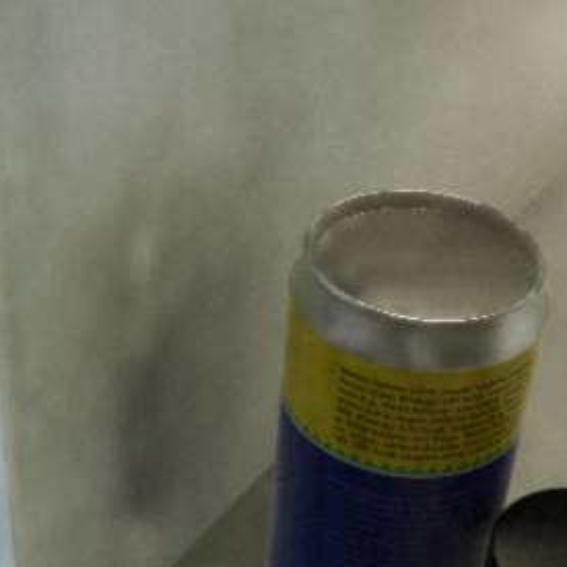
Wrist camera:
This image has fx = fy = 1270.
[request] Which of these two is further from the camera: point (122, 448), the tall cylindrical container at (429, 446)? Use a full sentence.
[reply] Out of point (122, 448) and the tall cylindrical container at (429, 446), the one further from the camera is point (122, 448).
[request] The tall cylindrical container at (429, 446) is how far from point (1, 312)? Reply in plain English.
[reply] Straight-line distance, point (1, 312) to the tall cylindrical container at (429, 446): 96 mm.
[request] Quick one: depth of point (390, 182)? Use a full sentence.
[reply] In this image, the depth of point (390, 182) is roughly 432 mm.
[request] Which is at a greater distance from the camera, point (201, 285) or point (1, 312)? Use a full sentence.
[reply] Of point (201, 285) and point (1, 312), the one farther from the camera is point (201, 285).
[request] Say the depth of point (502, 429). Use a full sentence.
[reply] In camera coordinates, point (502, 429) has a depth of 278 mm.
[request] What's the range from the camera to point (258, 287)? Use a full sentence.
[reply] The camera sees point (258, 287) at a depth of 374 mm.
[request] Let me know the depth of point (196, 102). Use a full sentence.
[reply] Point (196, 102) lies at roughly 308 mm from the camera.
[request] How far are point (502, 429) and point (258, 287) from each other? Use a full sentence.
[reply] The distance of point (502, 429) from point (258, 287) is about 114 mm.
